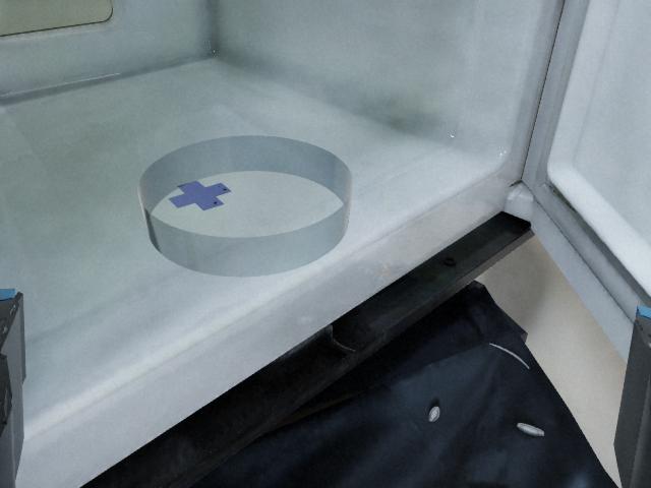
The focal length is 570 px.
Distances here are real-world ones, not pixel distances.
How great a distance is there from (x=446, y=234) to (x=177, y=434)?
15.9 cm

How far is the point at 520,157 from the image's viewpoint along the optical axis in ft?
1.034

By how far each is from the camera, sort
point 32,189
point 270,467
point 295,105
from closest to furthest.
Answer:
point 270,467, point 32,189, point 295,105

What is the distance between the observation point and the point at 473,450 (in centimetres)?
24.3

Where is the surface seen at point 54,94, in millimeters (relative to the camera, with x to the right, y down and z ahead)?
(-179, -99, 372)

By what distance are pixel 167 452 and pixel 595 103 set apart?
0.750 ft

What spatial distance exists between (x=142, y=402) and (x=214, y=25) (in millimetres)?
339

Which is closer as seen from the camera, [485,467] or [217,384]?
[217,384]

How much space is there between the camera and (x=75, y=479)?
0.177 meters

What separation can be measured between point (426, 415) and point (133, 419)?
13.3 cm

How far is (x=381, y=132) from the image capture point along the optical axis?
0.332 meters

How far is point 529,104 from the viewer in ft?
0.971

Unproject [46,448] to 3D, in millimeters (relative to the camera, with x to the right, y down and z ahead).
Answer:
(-81, 59, 164)

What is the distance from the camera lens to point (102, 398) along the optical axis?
17.1 centimetres

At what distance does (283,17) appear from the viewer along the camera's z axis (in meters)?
0.384

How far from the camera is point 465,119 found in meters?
0.314

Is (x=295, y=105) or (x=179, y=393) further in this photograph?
(x=295, y=105)
